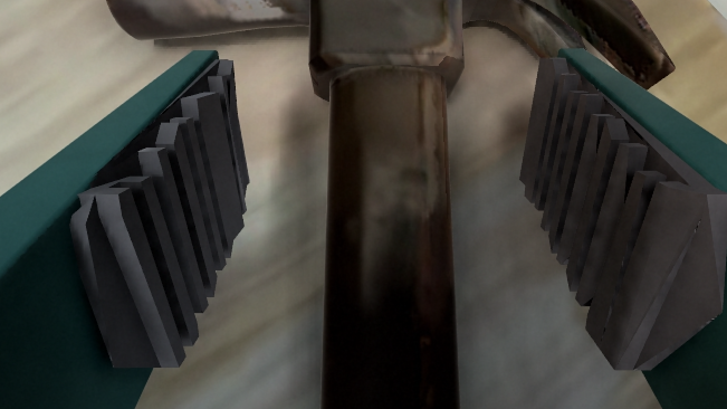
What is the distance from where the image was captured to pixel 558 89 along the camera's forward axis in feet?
0.223

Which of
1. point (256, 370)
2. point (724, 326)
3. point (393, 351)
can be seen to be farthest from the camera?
point (256, 370)

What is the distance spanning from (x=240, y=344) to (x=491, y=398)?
0.060m

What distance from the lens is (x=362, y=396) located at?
88mm

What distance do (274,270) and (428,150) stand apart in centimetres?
4.8

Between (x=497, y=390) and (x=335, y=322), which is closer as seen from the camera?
(x=335, y=322)

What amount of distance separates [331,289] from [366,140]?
31 millimetres

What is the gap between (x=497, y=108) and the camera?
12.9 cm

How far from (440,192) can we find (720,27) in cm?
12.1

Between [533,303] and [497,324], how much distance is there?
1.1 centimetres

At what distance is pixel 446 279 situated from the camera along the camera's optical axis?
0.312 ft

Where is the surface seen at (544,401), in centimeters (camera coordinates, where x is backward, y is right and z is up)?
(-11.4, 4.3, -4.7)

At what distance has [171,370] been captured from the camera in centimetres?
11.2

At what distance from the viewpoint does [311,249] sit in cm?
11.9

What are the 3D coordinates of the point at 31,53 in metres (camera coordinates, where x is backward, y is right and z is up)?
(-0.125, -0.085, 0.039)

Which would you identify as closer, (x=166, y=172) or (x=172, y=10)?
(x=166, y=172)

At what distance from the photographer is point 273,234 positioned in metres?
0.119

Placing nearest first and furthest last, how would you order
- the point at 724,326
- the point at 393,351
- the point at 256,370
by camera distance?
the point at 724,326 < the point at 393,351 < the point at 256,370

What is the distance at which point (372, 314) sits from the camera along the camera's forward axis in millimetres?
91

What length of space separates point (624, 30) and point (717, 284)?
77mm

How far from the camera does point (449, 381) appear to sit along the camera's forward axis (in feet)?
0.299

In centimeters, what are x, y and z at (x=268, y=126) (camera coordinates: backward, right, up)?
(-12.5, -2.4, 2.0)
